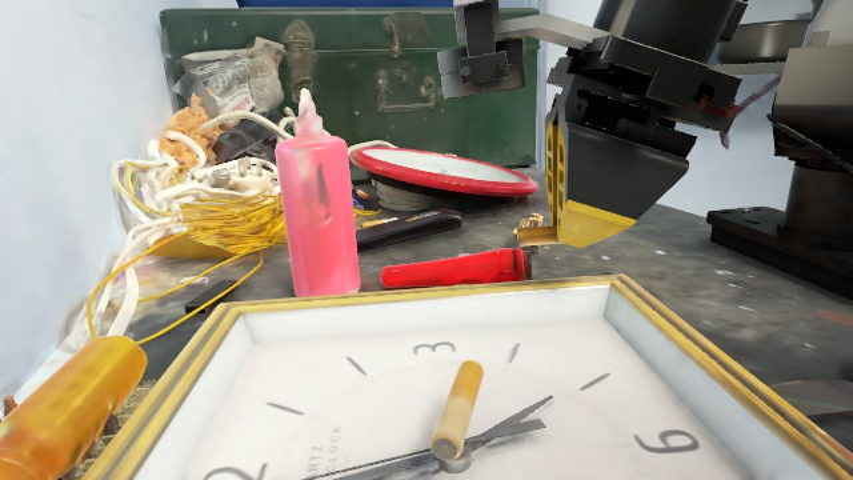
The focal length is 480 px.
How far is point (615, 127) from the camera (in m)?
0.229
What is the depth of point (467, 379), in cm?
18.1
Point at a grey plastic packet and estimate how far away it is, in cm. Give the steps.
Pixel: (253, 82)
Endpoints: (177, 82), (278, 74)
Size in pixels = √((278 − 177)² + (82 − 74)²) = 101 px
True size ≈ 14.7 cm
Distance = focal length × true size ÷ size in pixels = 480 × 14.7 ÷ 101 = 69.9 cm
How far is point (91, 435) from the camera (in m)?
0.194
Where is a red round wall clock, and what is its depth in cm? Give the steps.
Pixel: (449, 168)
Endpoints: (352, 161), (535, 191)
Size in pixels = √((535 − 352)² + (191 − 161)²) = 185 px
True size ≈ 24.0 cm
Distance = focal length × true size ÷ size in pixels = 480 × 24.0 ÷ 185 = 62.3 cm
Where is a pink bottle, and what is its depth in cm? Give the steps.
Pixel: (307, 186)
Endpoints: (284, 219), (353, 212)
Size in pixels = √((353 − 284)² + (219 − 212)²) = 69 px
True size ≈ 5.2 cm
Distance = focal length × true size ÷ size in pixels = 480 × 5.2 ÷ 69 = 36.2 cm
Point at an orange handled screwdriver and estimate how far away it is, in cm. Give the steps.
Pixel: (111, 368)
Endpoints: (42, 383), (93, 438)
Size in pixels = √((93 − 42)² + (438 − 383)²) = 75 px
True size ≈ 3.2 cm
Distance = focal length × true size ÷ size in pixels = 480 × 3.2 ÷ 75 = 20.5 cm
